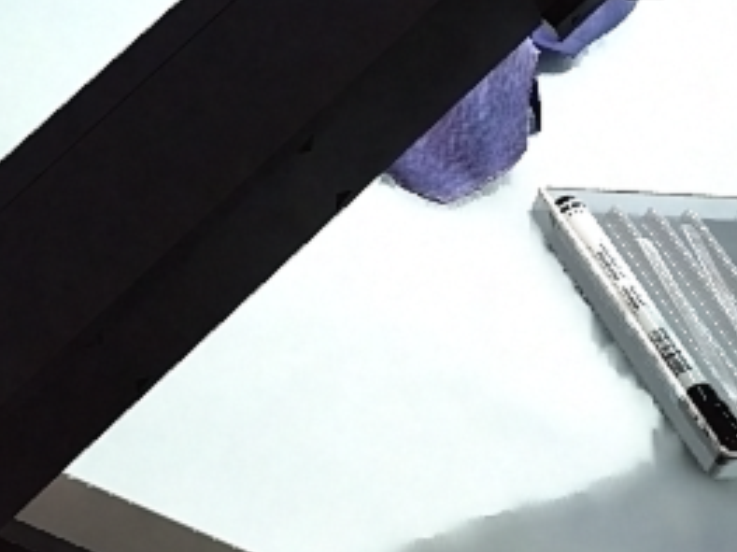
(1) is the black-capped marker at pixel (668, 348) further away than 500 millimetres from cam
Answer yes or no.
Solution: yes
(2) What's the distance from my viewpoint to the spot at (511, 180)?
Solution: 1104 millimetres
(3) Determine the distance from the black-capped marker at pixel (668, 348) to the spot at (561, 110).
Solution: 174 millimetres
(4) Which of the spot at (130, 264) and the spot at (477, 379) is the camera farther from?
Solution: the spot at (477, 379)
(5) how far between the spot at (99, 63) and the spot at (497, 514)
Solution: 240 millimetres
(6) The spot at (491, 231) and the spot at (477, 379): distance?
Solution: 97 millimetres
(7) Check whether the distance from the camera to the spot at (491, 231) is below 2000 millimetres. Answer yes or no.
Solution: yes
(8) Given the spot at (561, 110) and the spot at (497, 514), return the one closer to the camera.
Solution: the spot at (497, 514)
